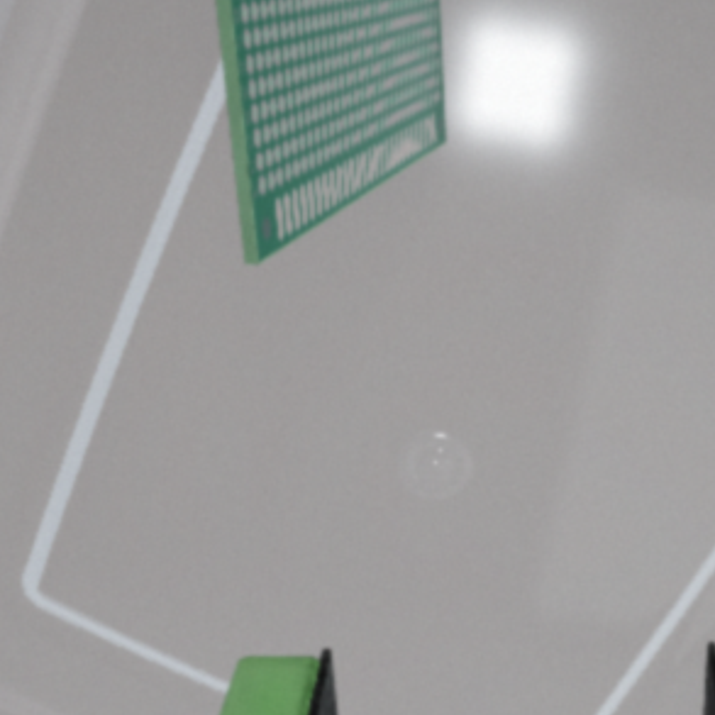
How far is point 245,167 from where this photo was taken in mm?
136

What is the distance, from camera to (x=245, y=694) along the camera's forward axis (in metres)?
0.097

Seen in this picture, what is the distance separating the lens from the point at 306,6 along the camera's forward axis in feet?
0.493

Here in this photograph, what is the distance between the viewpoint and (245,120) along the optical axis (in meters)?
0.135

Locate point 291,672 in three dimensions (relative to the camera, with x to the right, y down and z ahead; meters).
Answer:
(-0.005, 0.025, 0.099)

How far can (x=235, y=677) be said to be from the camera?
9.9 centimetres

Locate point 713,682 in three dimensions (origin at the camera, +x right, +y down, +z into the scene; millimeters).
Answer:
(28, 26, 95)

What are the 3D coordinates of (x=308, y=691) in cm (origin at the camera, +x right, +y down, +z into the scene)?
(-0.4, 2.6, 9.7)

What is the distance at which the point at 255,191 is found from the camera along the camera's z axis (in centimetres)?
13.8

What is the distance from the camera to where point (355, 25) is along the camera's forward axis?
167 millimetres

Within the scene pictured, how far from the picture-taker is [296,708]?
9.5 cm

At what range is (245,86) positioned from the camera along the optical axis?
0.443 feet
